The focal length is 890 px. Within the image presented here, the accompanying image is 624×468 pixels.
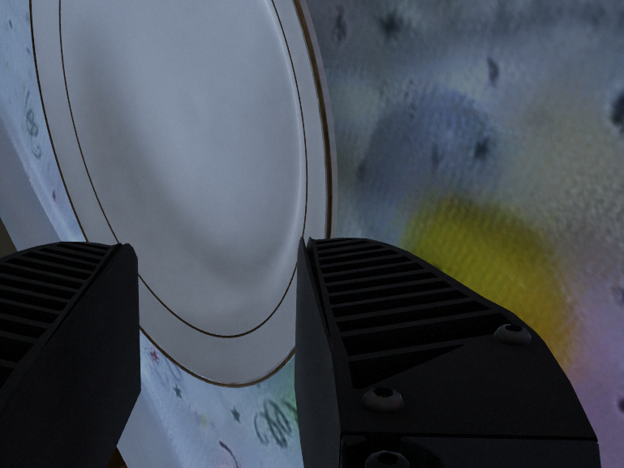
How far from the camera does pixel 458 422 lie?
3.08 inches

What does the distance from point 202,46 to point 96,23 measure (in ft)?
0.183

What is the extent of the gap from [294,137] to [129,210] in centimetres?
9.4

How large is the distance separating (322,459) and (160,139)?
184 mm

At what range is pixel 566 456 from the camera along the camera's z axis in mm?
74

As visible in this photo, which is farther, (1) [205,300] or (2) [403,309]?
(1) [205,300]

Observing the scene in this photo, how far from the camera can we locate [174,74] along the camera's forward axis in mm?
249

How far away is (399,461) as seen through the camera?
0.071 metres

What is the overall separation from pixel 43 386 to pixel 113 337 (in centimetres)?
2.8

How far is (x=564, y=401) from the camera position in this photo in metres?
0.083

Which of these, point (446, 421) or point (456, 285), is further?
point (456, 285)

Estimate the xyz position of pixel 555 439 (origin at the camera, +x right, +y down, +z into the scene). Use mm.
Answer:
(21, 18, 77)

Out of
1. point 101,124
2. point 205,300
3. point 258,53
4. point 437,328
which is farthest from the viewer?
point 101,124

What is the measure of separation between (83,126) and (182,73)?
59 millimetres

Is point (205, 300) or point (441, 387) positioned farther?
point (205, 300)

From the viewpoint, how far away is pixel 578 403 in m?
0.083

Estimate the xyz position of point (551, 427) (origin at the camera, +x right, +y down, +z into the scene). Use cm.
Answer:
(2.1, 1.7, 7.8)

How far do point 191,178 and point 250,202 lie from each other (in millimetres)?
30

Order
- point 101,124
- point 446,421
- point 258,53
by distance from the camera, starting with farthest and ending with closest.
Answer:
point 101,124 → point 258,53 → point 446,421

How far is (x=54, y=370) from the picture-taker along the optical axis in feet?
0.316

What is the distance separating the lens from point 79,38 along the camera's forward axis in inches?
10.91

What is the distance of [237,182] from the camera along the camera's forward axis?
238 millimetres

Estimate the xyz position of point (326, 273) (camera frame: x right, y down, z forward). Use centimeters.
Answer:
(0.2, 0.5, 11.3)
